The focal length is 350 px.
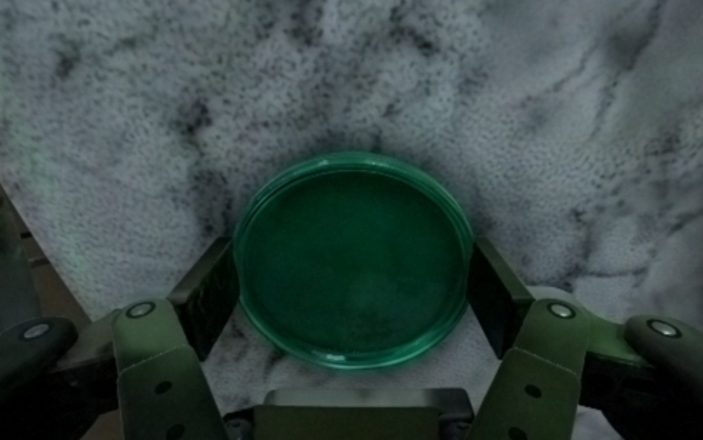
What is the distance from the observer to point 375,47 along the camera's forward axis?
9.9 cm

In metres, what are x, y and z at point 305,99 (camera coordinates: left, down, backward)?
(0.014, -0.037, -0.105)

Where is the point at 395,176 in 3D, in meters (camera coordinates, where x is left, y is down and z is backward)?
(-0.013, -0.014, -0.105)

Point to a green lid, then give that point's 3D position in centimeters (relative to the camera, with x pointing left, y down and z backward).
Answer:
(353, 263), at (-0.1, 1.5, -12.2)

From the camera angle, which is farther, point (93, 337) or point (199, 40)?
point (199, 40)

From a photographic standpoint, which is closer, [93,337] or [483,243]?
[93,337]

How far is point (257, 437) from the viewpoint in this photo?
0.055 m

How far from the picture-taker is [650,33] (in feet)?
0.314

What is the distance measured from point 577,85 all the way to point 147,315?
0.131 meters

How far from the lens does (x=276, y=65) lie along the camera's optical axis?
101mm

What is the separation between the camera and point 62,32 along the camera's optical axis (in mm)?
99

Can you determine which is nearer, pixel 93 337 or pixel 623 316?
pixel 93 337

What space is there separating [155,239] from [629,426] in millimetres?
145

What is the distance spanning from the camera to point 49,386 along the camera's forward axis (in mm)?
73

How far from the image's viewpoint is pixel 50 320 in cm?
7.7

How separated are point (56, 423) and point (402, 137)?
0.110 metres

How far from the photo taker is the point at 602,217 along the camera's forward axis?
11.9 centimetres

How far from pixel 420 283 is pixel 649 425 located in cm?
6.6
